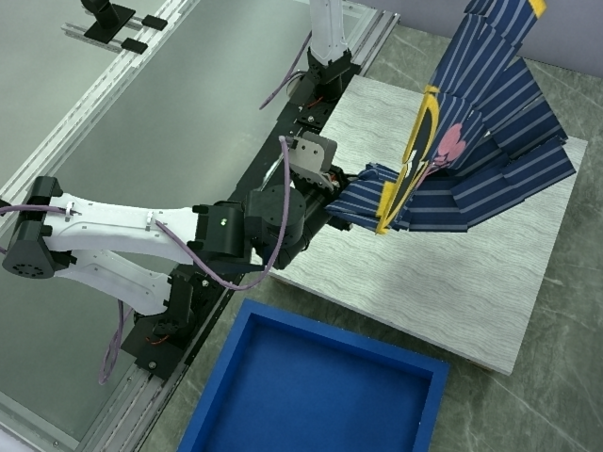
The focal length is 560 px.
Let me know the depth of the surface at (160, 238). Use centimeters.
69.9 centimeters
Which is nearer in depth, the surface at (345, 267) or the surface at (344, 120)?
The surface at (345, 267)
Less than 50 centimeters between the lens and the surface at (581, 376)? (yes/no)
No
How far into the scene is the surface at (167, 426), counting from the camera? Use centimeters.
97.7 centimeters
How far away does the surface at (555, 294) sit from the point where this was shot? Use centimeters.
100.0 centimeters
